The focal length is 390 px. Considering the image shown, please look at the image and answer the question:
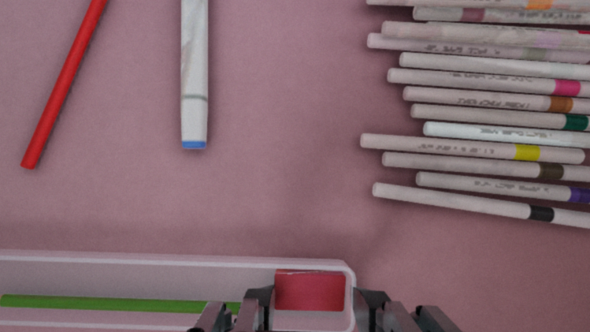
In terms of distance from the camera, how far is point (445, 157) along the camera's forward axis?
0.752ft

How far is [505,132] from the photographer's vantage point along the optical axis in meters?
0.228

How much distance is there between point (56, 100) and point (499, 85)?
265mm

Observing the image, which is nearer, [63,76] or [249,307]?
[249,307]

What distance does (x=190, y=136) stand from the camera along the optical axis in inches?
8.76

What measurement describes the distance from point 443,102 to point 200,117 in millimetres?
145

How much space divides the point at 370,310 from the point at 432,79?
0.139 meters

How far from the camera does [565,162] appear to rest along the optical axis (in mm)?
230

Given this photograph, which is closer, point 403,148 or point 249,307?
point 249,307

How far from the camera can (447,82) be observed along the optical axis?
230mm

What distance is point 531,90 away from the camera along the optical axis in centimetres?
23.0

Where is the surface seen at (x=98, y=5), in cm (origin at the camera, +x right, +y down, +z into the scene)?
(-11.9, -9.7, 23.3)

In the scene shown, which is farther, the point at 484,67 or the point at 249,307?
the point at 484,67

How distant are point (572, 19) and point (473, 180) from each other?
0.373 feet

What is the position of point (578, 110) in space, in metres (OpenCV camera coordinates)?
(0.168, -0.033, 0.230)

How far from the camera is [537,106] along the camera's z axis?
0.229 metres

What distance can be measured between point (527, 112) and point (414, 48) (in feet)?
0.251

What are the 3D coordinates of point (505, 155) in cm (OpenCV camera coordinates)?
(12.4, -0.6, 22.9)

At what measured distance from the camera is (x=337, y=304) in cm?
21.3

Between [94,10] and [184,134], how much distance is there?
9.5 centimetres

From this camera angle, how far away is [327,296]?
21.4cm
